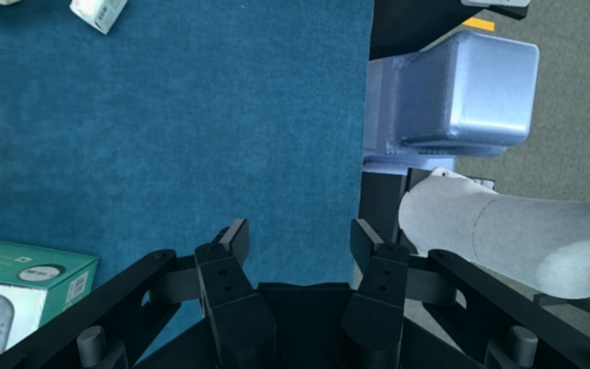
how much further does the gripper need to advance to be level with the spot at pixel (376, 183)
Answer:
39.5 cm.
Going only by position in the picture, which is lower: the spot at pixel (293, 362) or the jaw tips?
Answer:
The spot at pixel (293, 362).
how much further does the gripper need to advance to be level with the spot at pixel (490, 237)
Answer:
14.3 cm.
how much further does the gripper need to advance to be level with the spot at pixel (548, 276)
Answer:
8.5 cm.
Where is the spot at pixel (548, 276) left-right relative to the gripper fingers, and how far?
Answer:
26.7 cm right.
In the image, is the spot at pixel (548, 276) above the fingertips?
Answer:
No.
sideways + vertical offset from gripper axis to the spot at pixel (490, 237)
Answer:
24.9 cm right, 6.5 cm down.
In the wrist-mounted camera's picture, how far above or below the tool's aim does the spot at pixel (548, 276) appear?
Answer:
8.4 cm down.
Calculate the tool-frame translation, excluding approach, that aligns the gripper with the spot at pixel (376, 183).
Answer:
18.9 cm right, 4.3 cm down.
